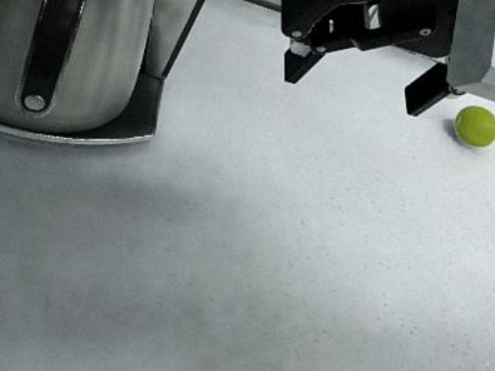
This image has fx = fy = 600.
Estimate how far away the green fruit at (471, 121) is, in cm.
81.3
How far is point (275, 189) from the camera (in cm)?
57.1
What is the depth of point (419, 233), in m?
0.626
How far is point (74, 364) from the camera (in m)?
0.362
